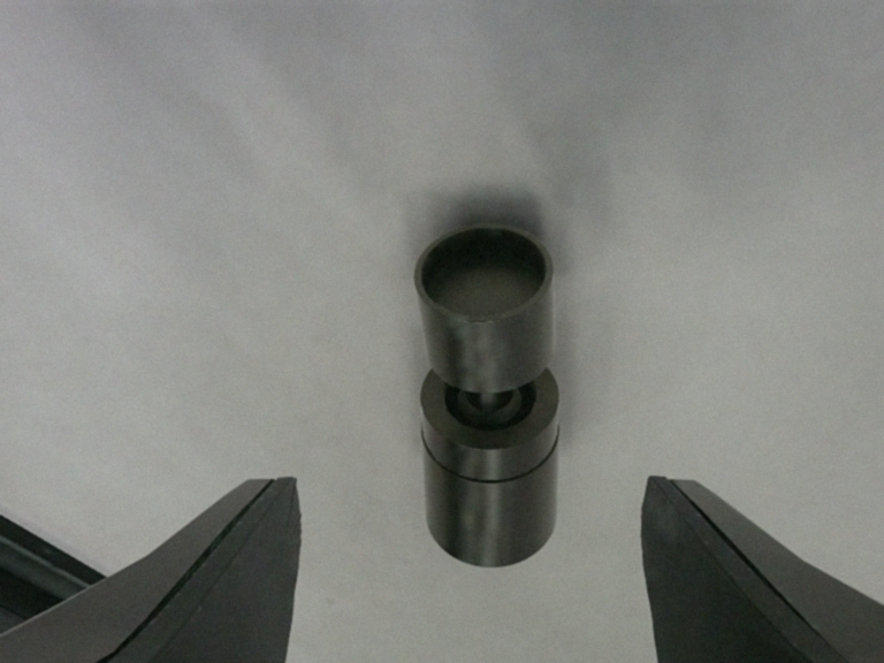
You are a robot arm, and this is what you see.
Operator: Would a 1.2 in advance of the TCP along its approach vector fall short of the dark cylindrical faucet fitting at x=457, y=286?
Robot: yes
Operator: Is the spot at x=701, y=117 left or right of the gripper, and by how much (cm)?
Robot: Laterally, the spot at x=701, y=117 lies away from the gripper tips by 3.8 cm right.
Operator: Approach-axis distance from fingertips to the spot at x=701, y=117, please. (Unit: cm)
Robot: Moving straight along its axis, the tool tip reaches the level of the spot at x=701, y=117 after 5.7 cm.
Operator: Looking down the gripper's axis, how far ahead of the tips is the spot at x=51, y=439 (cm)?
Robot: Only counting the approach direction, the spot at x=51, y=439 is forward of the fingertip plane by 5.2 cm.
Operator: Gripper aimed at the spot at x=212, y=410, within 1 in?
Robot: no
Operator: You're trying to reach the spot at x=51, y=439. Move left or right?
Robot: Compared with the jaws, the spot at x=51, y=439 is off to the left.
